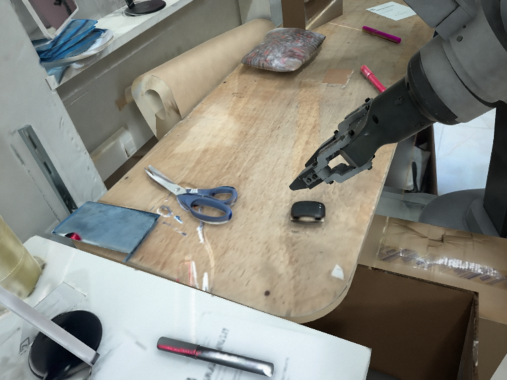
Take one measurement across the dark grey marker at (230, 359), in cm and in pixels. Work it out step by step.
Actual span ≈ 8.7 cm
Endpoints: (196, 351), (273, 370)
Span in the image = √((273 − 196)² + (370 − 351)²) = 79 px
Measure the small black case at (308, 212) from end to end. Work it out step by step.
Actual span ≈ 5.2 cm
Endpoints: (289, 212), (325, 212)
Span in the image = 325 − 289 = 36 px
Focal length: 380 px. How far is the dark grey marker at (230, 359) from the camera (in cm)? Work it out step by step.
Depth = focal length × actual span ÷ span in the image = 380 × 8.7 ÷ 79 = 41.8 cm
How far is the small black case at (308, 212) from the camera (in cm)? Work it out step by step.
Depth = focal length × actual span ÷ span in the image = 380 × 5.2 ÷ 36 = 54.9 cm
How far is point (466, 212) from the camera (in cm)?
138.3
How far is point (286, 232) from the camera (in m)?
0.555
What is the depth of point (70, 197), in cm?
66.9
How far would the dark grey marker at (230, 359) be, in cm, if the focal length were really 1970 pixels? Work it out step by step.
Depth = focal length × actual span ÷ span in the image = 1970 × 8.7 ÷ 79 = 216.9 cm
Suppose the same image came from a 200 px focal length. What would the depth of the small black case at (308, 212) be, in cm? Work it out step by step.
Depth = focal length × actual span ÷ span in the image = 200 × 5.2 ÷ 36 = 28.9 cm
